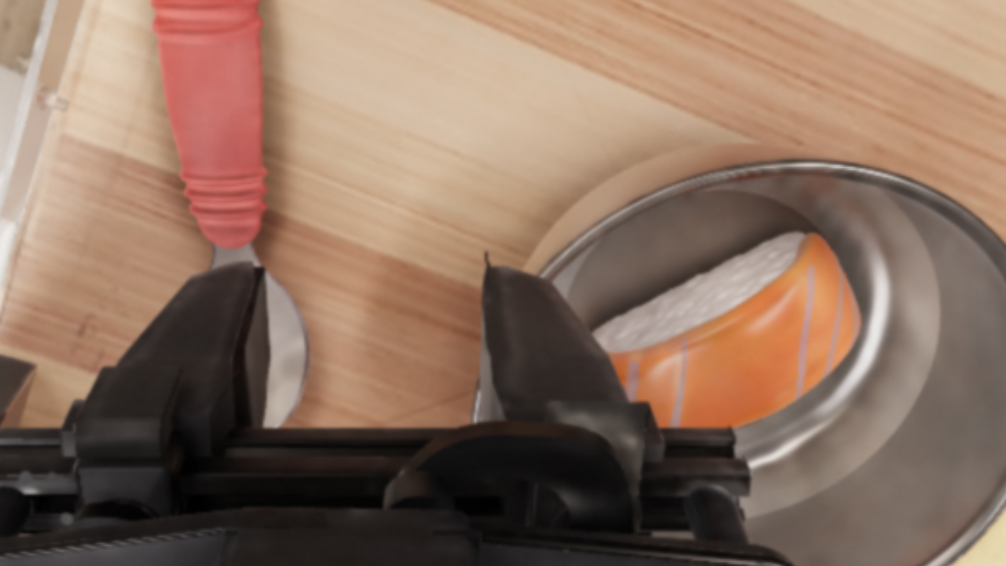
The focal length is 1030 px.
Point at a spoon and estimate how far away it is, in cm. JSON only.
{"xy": [208, 31], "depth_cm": 21.0}
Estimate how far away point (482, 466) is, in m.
0.118
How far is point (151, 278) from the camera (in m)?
0.247
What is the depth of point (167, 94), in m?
0.217
